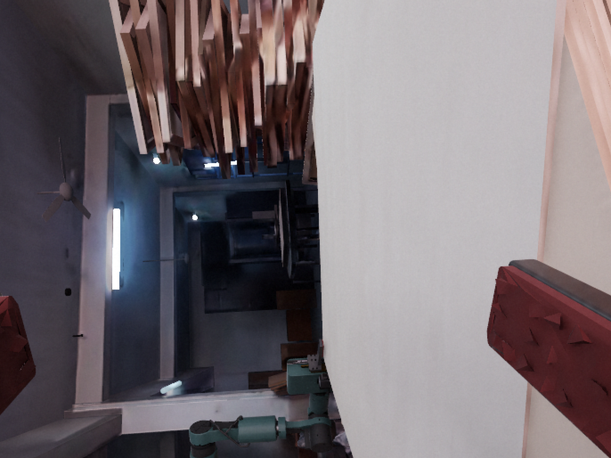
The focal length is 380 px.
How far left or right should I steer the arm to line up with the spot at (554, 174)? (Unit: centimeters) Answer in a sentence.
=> Seen from the wrist camera, the spot at (554, 174) is offset from the fingertips by 10.6 cm to the right.
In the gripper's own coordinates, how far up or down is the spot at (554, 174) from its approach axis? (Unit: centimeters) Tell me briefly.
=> It's 1.7 cm up.
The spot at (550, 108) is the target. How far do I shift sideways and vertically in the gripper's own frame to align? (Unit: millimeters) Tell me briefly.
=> Go 103 mm to the right and 40 mm up.
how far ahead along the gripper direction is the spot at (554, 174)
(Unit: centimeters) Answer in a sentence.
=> The fingertips would draw even with the spot at (554, 174) after a forward move of 7.1 cm.
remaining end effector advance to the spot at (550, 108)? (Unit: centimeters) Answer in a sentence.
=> The spot at (550, 108) lies ahead of the gripper tips, along the gripper axis, by 7.6 cm.
